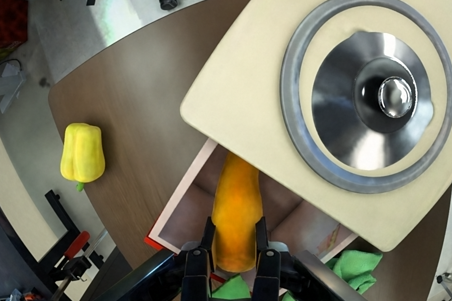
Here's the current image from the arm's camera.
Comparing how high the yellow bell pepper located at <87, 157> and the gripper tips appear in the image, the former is higher.
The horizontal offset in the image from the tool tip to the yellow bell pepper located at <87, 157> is 15 cm to the left.
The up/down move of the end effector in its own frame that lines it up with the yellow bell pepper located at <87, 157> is 5 cm up.
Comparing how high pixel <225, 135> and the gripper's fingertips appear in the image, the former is higher.
